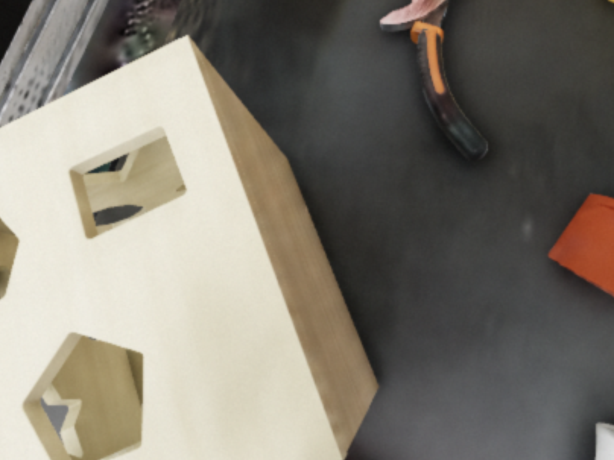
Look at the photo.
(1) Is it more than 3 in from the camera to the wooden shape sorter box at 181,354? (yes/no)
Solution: Yes
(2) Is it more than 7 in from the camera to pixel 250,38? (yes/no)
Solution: Yes
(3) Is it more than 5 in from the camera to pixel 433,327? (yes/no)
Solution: Yes
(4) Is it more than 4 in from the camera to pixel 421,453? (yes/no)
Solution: Yes
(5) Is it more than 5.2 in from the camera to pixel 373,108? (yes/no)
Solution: Yes
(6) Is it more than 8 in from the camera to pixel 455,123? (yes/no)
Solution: Yes
